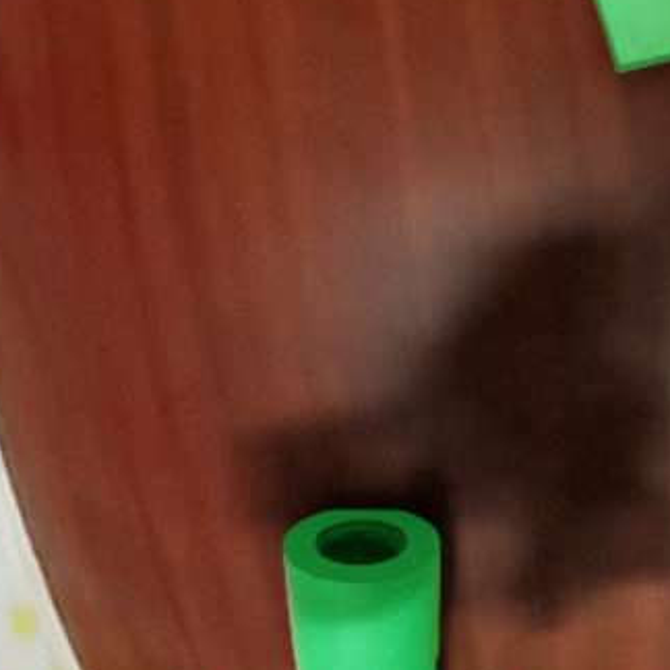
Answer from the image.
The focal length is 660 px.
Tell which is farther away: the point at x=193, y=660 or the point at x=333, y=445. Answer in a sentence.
When the point at x=193, y=660 and the point at x=333, y=445 are compared by camera distance, the farther is the point at x=193, y=660.
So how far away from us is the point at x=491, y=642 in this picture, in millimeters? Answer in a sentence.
In camera coordinates, the point at x=491, y=642 has a depth of 188 mm.
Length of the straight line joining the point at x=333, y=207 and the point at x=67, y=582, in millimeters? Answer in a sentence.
In the real scene, the point at x=333, y=207 and the point at x=67, y=582 are separated by 191 mm, point to point.
